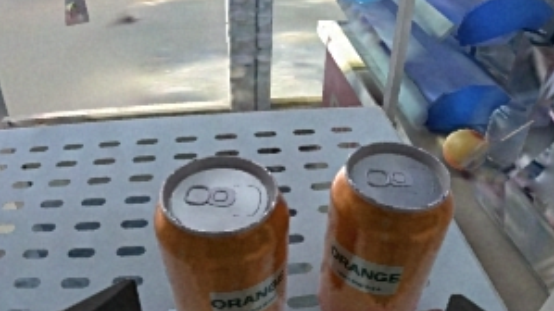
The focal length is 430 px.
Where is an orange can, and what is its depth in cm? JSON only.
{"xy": [382, 197], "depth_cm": 20.1}
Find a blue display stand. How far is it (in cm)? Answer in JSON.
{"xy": [428, 91], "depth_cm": 56.7}
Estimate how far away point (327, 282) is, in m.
0.24
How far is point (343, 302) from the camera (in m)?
0.23
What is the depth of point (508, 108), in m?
0.45
